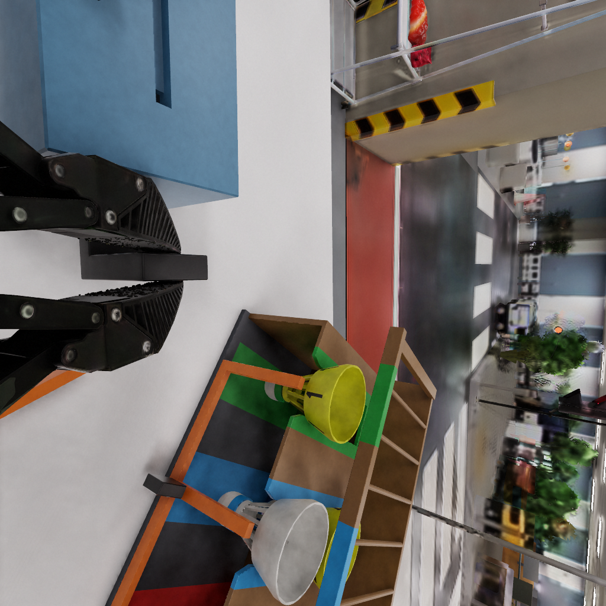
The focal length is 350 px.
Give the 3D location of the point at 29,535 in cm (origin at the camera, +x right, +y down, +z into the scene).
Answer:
(-18.2, 15.4, 23.3)

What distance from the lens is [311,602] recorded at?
1.065ft

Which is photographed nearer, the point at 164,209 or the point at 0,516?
the point at 164,209

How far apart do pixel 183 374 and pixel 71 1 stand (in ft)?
0.863

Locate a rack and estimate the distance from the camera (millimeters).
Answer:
(348, 67), 1660 millimeters

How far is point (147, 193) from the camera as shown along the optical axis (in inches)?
5.87

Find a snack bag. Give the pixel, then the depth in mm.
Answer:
[415,18], 1607 mm

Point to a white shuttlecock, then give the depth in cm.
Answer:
(298, 526), 28.9 cm

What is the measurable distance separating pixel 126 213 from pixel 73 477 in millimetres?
223

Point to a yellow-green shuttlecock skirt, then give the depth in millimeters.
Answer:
(322, 406), 277 millimeters

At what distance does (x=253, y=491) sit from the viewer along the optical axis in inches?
15.72

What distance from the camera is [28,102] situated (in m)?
0.145

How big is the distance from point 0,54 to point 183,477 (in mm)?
306

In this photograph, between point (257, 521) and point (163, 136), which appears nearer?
point (163, 136)

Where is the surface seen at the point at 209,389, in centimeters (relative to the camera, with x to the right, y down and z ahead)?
(-9.1, 8.4, 34.0)

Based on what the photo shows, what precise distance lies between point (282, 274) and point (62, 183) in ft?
1.093

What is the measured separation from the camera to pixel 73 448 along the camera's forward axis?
25.2cm

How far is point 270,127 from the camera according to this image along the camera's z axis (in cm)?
40.3

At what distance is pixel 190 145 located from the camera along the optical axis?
0.195m

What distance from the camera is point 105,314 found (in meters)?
0.123

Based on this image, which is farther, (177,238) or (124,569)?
(124,569)
